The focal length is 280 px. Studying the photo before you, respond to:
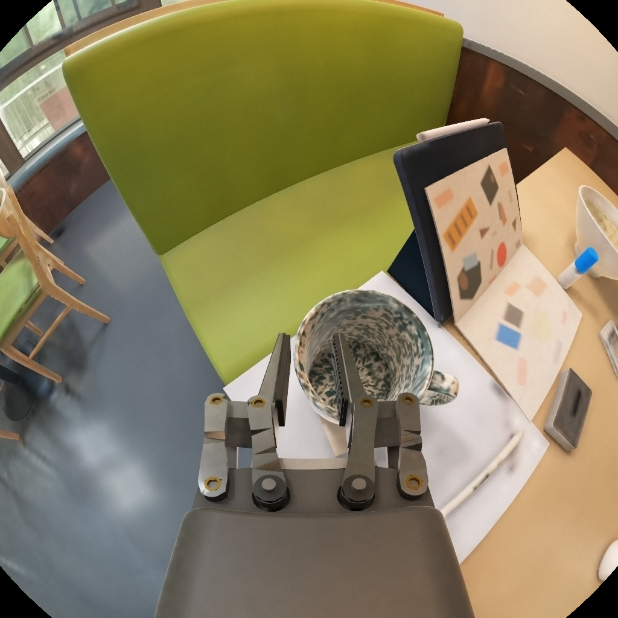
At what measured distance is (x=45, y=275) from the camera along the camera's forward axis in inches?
27.04

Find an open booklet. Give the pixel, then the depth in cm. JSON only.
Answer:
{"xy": [496, 291], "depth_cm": 28.9}

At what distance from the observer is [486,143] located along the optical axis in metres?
0.24

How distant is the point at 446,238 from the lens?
231mm

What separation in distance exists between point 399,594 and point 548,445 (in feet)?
1.01

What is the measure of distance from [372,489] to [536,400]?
286 millimetres

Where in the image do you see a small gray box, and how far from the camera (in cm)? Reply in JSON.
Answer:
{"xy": [567, 417], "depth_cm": 20.0}

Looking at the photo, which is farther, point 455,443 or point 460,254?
point 460,254

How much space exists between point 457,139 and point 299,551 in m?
0.33

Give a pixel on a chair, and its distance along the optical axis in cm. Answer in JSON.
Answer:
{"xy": [14, 289], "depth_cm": 64.0}

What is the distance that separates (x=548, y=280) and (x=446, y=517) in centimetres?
34.6

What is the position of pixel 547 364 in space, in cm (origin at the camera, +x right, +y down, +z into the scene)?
(29.1, 6.7, 24.5)

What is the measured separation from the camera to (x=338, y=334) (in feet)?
0.59

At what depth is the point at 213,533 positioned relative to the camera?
0.06m

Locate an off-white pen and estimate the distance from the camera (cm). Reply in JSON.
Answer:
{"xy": [458, 499], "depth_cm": 18.3}

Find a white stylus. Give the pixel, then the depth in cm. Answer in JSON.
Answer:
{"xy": [459, 127], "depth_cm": 21.5}

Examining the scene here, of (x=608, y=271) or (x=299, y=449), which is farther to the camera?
(x=608, y=271)

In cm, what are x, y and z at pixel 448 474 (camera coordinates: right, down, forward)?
(12.9, 15.4, 20.3)

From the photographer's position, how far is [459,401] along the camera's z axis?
23.5 cm

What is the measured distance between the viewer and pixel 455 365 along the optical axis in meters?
0.25

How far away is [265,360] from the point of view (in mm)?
258

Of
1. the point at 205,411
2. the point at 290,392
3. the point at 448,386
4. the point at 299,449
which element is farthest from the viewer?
the point at 290,392
